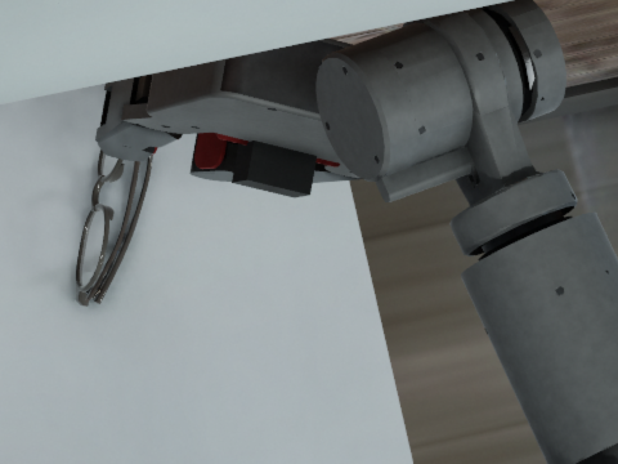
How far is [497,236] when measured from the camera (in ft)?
4.968

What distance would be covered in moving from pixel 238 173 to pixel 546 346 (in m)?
0.354

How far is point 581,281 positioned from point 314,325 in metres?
0.574

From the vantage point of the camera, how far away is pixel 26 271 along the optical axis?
2038mm

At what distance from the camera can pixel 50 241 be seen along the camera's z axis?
2042mm

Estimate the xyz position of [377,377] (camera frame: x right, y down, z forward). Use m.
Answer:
(0.045, 0.094, 2.051)

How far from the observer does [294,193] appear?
1806 mm

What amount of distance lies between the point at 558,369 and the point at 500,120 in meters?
0.124

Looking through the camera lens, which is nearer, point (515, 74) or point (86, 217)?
point (515, 74)

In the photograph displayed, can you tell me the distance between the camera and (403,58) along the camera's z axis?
1502 millimetres

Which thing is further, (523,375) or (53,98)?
(53,98)

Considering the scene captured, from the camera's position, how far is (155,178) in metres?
2.053

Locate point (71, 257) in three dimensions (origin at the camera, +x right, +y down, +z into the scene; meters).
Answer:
(-0.154, 0.016, 2.042)

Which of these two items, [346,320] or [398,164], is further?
[346,320]

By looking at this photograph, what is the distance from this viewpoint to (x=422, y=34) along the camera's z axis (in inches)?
59.67

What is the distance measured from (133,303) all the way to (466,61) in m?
0.583

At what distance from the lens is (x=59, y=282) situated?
203.9 centimetres
